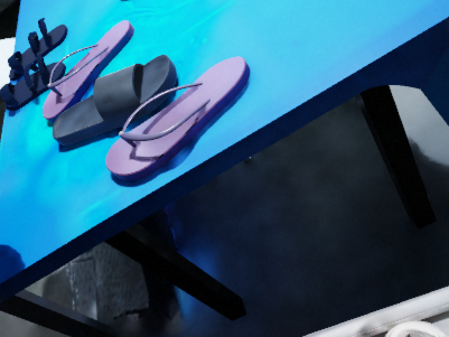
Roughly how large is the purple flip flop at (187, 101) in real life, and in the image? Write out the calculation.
Actual size ≈ 24.6 cm
Opposite edges: (113, 174), (233, 57)
Size in pixels = √((233 − 113)² + (174 − 57)²) = 168 px
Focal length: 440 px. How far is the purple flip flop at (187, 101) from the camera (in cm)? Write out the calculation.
Distance = focal length × actual size ÷ size in pixels = 440 × 24.6 ÷ 168 = 64.4 cm
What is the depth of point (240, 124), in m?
0.584
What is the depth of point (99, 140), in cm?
73.8
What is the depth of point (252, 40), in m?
0.673
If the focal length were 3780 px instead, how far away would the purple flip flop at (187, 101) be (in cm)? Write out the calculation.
Distance = focal length × actual size ÷ size in pixels = 3780 × 24.6 ÷ 168 = 553.5 cm
